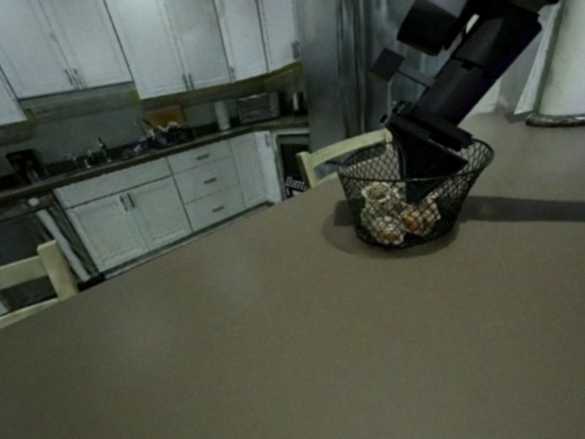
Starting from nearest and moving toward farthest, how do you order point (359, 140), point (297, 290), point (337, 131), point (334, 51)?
1. point (297, 290)
2. point (359, 140)
3. point (334, 51)
4. point (337, 131)

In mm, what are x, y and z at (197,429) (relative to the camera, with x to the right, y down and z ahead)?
(-74, 160, 182)

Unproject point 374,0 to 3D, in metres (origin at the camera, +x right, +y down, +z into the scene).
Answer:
(0.325, -0.925, 1.129)

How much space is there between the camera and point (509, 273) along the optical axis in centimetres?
29.9

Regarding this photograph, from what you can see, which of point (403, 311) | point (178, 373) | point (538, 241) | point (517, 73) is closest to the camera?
point (178, 373)

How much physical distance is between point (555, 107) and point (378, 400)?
2.958ft

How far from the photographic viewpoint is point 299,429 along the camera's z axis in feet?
0.592

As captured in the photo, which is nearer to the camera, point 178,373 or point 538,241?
point 178,373

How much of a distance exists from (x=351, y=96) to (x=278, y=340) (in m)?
1.403

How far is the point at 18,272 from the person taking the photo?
420mm

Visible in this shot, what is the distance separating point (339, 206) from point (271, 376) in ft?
1.146

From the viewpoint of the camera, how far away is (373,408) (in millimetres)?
191

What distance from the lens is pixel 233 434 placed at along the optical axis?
17.9 cm

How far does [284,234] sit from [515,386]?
1.004ft

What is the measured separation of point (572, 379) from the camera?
203 millimetres

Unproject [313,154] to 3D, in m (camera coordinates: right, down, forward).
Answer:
(0.056, -0.215, 0.859)

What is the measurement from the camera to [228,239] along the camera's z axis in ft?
1.481

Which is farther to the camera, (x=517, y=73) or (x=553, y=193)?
(x=517, y=73)

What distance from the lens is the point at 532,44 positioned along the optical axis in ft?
3.585

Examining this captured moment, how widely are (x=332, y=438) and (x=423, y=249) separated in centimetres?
24.9

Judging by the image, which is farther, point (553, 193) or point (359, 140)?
point (359, 140)

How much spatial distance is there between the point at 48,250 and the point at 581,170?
3.170ft

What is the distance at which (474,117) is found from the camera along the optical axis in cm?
103.7
